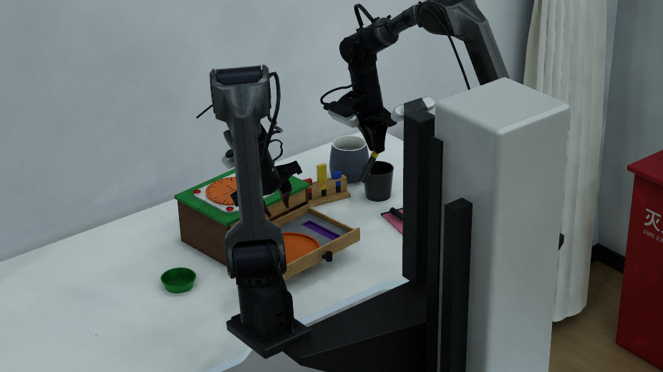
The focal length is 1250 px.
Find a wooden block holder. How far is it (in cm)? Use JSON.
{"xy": [328, 192], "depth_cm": 280.8}
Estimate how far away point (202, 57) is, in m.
2.764
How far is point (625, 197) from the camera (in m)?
3.779
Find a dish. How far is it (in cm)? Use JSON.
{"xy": [179, 275], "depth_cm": 255.2}
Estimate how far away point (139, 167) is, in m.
2.779
